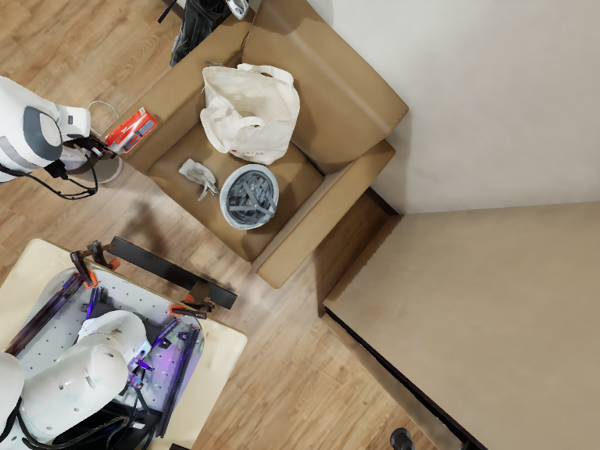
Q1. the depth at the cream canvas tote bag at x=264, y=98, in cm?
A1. 115.4 cm

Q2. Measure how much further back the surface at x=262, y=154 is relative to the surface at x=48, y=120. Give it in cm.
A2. 59.2 cm

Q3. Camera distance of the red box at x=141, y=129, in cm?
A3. 93.8 cm

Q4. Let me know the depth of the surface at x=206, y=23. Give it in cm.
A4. 107.8 cm

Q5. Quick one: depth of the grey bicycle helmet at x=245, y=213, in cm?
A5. 124.6 cm

